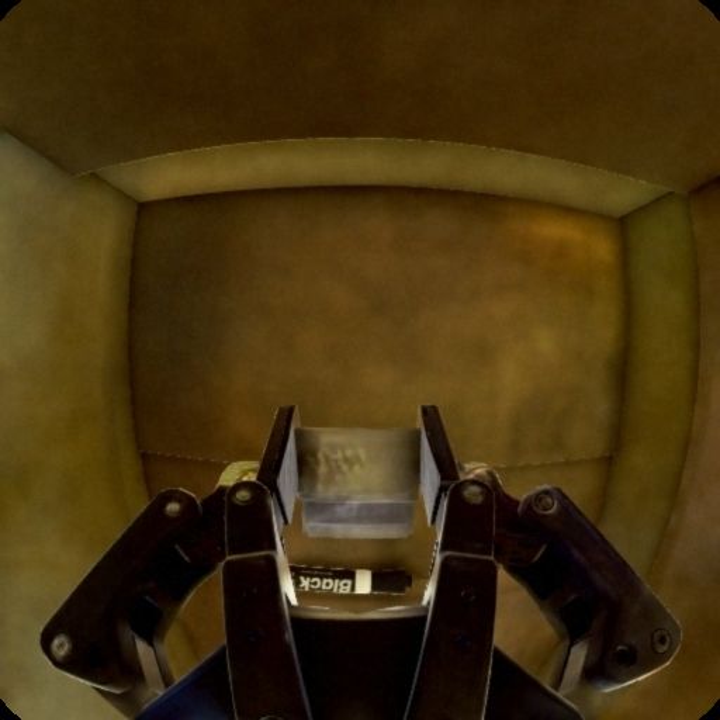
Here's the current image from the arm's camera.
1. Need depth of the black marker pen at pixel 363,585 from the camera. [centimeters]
Around 18.7 cm.
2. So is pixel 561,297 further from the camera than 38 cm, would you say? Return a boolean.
False
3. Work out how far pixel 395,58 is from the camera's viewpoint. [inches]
Around 2.9 in.
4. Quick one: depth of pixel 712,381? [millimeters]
Around 104 mm.
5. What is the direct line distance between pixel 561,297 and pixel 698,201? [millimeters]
Around 112 mm.
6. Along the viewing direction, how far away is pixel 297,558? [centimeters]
Around 20.7 cm.
